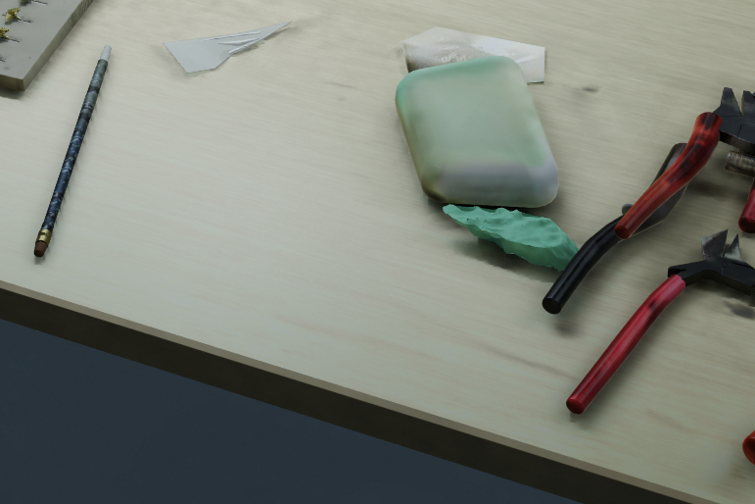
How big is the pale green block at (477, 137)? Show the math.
Physical size ~ 7.4 cm
Edge pixels: (412, 159), (539, 118)
Apparent size = sqrt((539 - 412)**2 + (159 - 118)**2) = 133 px
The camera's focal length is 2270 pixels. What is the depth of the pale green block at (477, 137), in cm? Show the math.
Distance from the camera = focal length * physical size / apparent size = 2270 * 7.4 / 133 = 126.3 cm
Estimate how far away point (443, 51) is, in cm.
133.6
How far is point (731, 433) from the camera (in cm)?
111.0
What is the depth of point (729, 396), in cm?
112.8
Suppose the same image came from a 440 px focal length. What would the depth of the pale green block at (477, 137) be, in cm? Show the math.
Distance from the camera = focal length * physical size / apparent size = 440 * 7.4 / 133 = 24.5 cm
